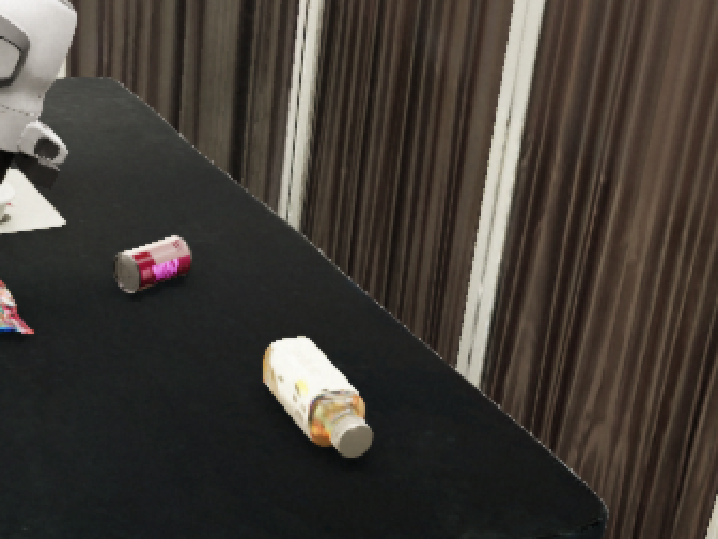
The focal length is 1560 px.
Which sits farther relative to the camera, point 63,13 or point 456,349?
point 456,349

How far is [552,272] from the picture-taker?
8.078ft

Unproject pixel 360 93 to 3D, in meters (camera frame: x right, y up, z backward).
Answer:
(0.001, 0.309, -2.762)

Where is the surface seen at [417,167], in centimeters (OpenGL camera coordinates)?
(10.0, 17.2, -267.4)

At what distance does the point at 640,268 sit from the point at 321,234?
2.585 feet

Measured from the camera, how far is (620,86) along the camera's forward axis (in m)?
2.281

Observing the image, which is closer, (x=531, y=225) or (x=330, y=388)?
(x=330, y=388)

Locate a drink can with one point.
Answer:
(144,266)

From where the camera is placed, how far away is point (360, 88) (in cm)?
275.9

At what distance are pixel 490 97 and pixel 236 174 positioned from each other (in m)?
0.651

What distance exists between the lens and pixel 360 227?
2834mm

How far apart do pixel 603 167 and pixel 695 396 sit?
36.2 cm

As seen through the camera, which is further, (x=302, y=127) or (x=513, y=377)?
(x=302, y=127)

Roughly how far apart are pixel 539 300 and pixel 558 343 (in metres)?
0.075

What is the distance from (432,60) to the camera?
2.592 m

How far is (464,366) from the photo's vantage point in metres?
2.662

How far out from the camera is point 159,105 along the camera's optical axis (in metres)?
2.928

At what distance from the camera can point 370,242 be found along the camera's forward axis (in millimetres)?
2817

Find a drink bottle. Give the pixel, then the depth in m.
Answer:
[300, 381], 1.660 m
